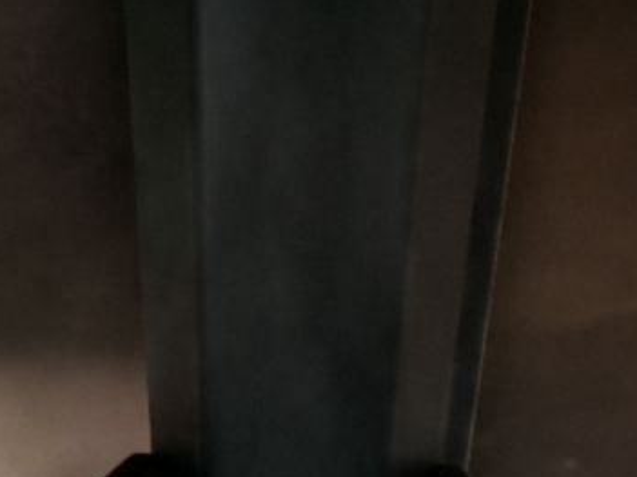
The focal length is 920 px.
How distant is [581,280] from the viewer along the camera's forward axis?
143 millimetres

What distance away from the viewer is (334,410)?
0.093 meters

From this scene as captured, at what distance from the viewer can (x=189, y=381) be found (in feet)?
0.316

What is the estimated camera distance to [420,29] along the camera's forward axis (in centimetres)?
7.7

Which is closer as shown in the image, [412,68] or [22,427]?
[412,68]

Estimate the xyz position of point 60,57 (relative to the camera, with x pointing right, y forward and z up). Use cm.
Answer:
(-3.6, 12.7, 2.5)

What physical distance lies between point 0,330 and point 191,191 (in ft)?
0.250

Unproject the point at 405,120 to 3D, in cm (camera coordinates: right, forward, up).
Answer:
(0.8, 8.1, 1.0)

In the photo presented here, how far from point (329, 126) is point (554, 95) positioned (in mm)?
60

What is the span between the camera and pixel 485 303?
0.132m

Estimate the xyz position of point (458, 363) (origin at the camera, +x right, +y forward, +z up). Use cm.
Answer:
(2.0, 13.4, -1.8)

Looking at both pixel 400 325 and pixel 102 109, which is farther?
pixel 102 109

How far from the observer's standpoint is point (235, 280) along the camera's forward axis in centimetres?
8.7

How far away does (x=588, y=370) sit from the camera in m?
0.151

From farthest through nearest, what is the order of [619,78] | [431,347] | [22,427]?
[22,427], [619,78], [431,347]

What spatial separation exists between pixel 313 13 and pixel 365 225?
0.79 inches

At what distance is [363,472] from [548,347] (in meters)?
0.061

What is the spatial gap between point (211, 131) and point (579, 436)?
0.337ft

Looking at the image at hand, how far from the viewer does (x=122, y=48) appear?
127 mm

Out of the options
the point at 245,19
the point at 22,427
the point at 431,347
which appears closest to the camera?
the point at 245,19

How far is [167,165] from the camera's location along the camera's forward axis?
0.089 meters

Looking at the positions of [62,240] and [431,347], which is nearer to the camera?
[431,347]
